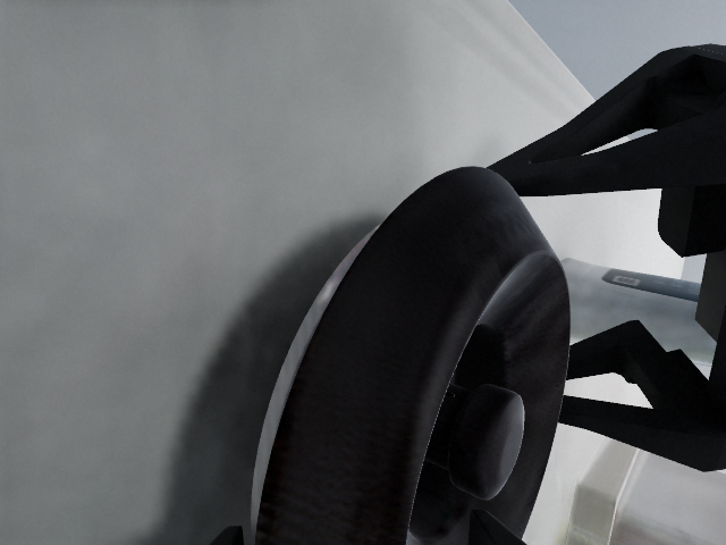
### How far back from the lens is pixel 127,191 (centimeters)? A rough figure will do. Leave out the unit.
9

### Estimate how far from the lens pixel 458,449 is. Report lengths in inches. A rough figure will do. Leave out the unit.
5

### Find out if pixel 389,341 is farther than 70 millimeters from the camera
Yes.

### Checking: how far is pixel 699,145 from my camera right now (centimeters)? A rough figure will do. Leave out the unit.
13

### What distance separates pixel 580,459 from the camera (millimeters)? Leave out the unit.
592

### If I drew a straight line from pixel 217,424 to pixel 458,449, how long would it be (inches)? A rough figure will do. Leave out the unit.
2

